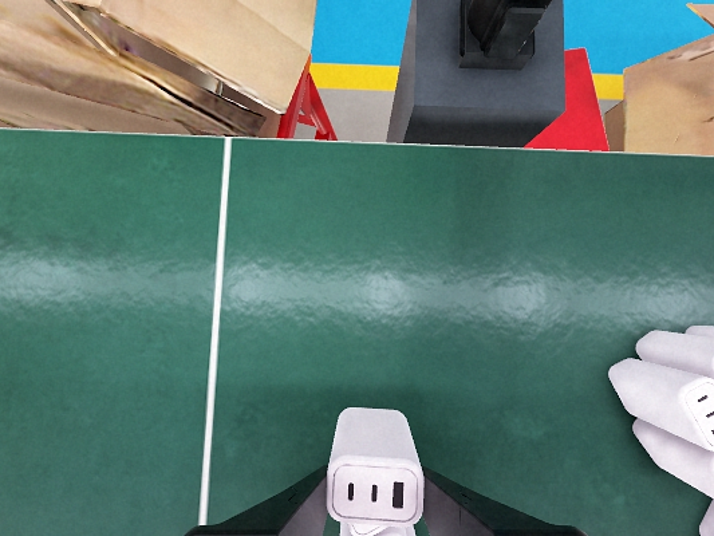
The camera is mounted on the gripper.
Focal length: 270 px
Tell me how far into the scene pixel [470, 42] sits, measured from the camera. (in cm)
approx. 23.4 cm
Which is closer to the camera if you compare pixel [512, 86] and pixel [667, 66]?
pixel [512, 86]
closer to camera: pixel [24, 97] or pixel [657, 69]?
pixel [24, 97]
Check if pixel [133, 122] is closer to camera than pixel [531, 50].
no
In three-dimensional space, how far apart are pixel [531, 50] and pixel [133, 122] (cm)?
approx. 41.3 cm
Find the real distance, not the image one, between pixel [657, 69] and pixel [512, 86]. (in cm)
approx. 90.7 cm
